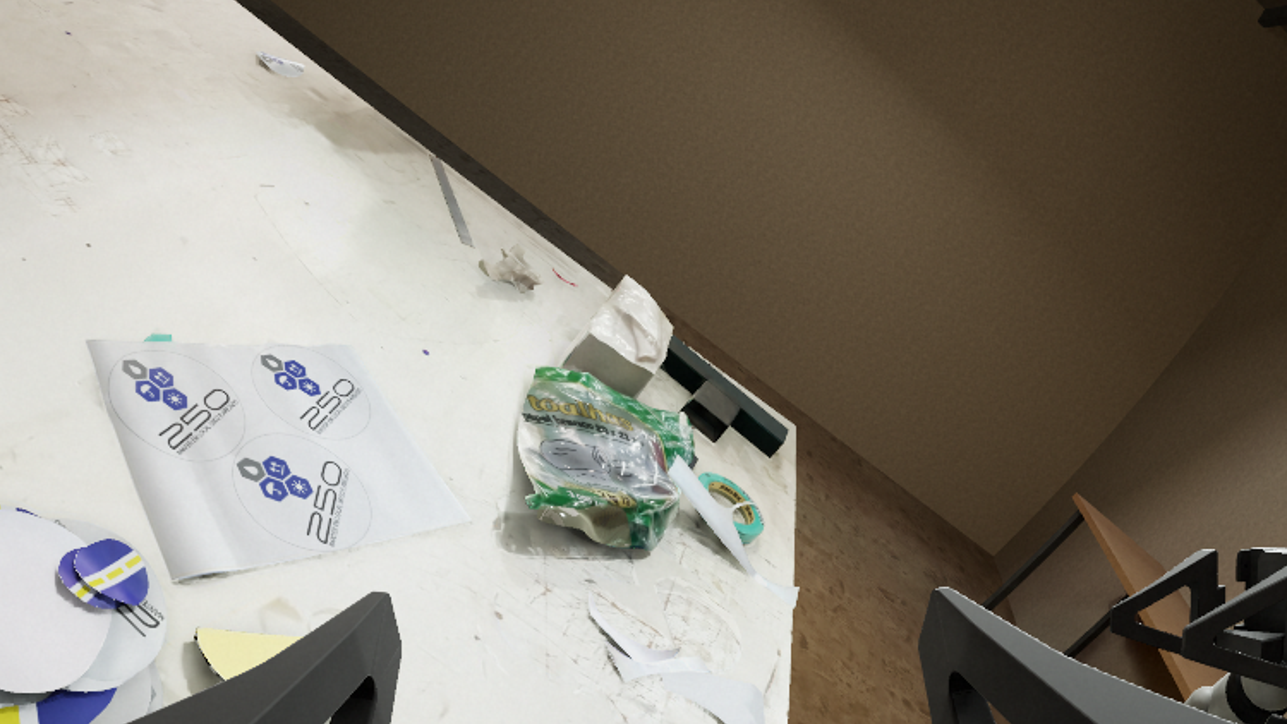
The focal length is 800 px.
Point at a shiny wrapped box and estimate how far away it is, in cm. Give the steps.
Pixel: (620, 343)
Edge pixels: (590, 319), (655, 370)
Span in pixels = √((655 − 590)² + (370 − 319)²) = 83 px
True span ≈ 10.9 cm
Depth = focal length × true span ÷ span in pixels = 800 × 10.9 ÷ 83 = 105.1 cm
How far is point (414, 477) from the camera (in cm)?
67.9
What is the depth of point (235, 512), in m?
0.514
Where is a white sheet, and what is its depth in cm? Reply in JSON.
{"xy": [261, 446], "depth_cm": 58.5}
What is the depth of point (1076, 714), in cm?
7.2
